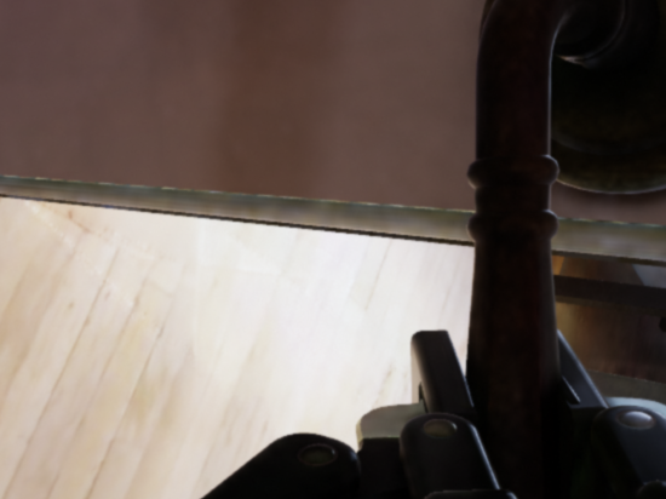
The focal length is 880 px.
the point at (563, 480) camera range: 14.3 centimetres.
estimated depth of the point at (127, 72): 30.0 centimetres.
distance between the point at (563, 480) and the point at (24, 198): 28.3 centimetres.
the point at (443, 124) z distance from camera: 22.2 centimetres.
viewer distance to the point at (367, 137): 23.7 centimetres.
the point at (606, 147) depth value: 18.7 centimetres.
